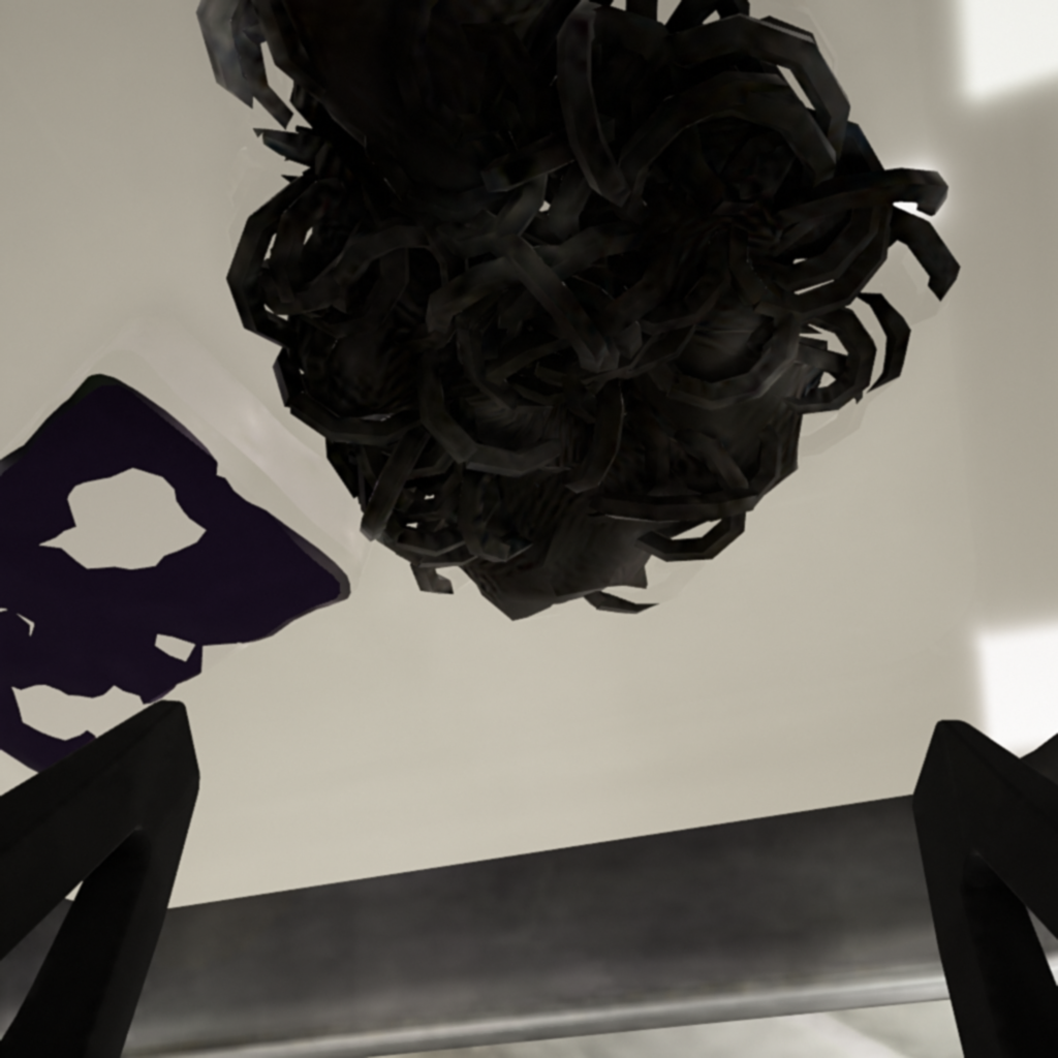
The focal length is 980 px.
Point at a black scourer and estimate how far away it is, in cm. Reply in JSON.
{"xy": [693, 397], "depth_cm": 15.4}
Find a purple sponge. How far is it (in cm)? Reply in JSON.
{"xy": [201, 604], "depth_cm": 19.9}
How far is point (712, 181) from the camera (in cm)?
13.1
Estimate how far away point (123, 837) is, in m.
0.101
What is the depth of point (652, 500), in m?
0.158
